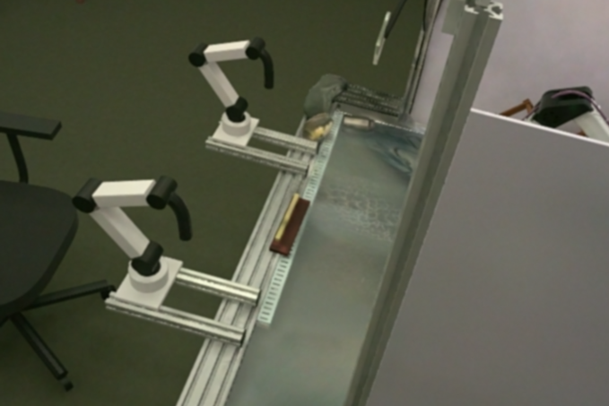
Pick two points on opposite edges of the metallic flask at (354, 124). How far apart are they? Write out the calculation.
True size: about 10.6 cm
Endpoints: (341, 122), (373, 127)
Size in pixels = sqrt((373 - 341)^2 + (127 - 122)^2) = 32 px
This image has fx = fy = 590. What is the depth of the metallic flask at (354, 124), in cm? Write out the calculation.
Depth = focal length * true size / size in pixels = 590 * 10.6 / 32 = 195.4 cm
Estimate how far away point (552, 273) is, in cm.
60.1
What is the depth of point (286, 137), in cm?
179.6
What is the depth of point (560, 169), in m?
0.52
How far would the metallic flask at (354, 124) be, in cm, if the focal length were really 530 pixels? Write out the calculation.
Depth = focal length * true size / size in pixels = 530 * 10.6 / 32 = 175.6 cm
